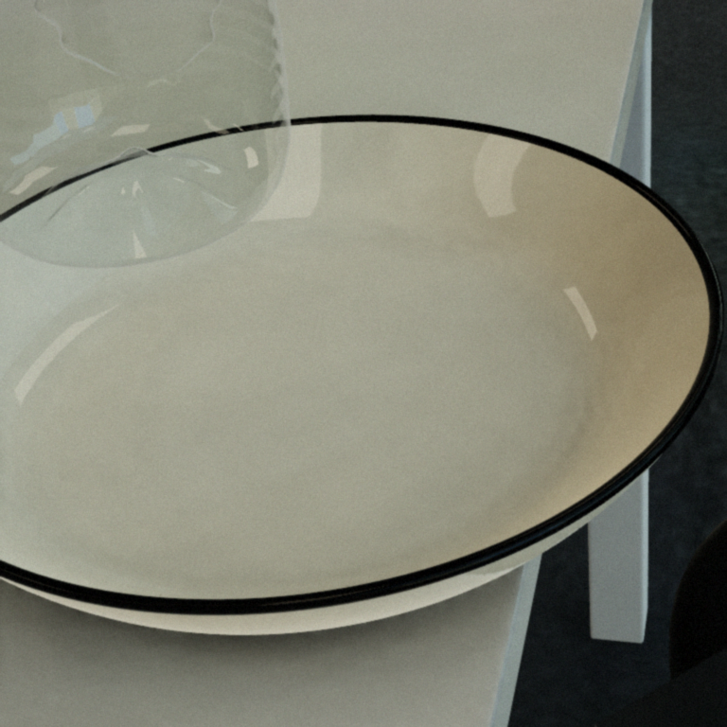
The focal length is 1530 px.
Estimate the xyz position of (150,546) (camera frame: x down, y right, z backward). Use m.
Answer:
(0.037, -0.043, -0.309)

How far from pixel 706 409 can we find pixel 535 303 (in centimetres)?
122.1

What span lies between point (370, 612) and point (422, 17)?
31.9cm

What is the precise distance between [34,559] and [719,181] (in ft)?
5.645

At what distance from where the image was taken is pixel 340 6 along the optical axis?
21.83 inches

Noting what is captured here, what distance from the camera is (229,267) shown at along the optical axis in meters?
0.393

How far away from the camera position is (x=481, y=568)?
262 millimetres

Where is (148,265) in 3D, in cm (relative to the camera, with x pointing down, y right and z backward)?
(-2.5, -5.5, -39.1)

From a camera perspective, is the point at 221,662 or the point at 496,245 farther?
the point at 496,245

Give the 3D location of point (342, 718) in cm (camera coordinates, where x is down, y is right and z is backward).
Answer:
(6.5, -0.4, -27.9)

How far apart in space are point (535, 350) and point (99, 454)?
0.332 feet

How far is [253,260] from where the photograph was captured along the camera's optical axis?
0.394 m

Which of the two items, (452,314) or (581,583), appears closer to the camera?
(452,314)

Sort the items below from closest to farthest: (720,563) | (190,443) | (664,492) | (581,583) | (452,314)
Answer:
(190,443), (452,314), (720,563), (581,583), (664,492)

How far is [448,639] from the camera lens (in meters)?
0.292

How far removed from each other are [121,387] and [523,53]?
215mm

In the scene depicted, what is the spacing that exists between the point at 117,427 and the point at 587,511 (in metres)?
0.121

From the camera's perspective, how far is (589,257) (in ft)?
1.191

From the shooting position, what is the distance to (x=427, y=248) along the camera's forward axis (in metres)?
0.389

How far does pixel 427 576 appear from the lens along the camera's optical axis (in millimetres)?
258

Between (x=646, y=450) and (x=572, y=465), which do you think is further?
(x=572, y=465)

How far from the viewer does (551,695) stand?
1259 millimetres

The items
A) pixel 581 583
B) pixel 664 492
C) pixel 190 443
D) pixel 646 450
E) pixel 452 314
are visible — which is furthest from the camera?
pixel 664 492
